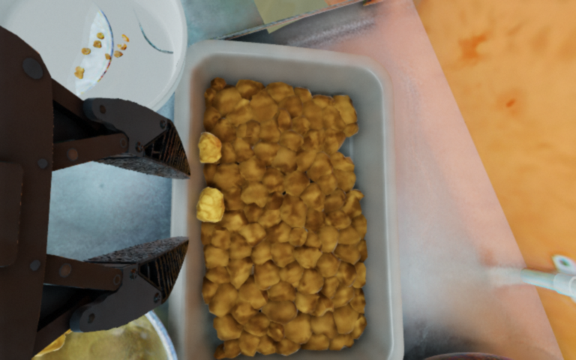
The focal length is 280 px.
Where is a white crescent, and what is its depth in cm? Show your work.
Location: (97, 65)
Edges: (86, 91), (108, 21)
Apparent span = √((108 - 86)² + (91 - 21)²) = 73 px
Physical span ≈ 6.5 cm
Distance = focal length · physical span / apparent span = 280 · 6.5 / 73 = 24.9 cm
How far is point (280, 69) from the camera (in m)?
0.268
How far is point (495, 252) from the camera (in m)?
0.331
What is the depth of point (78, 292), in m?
0.106
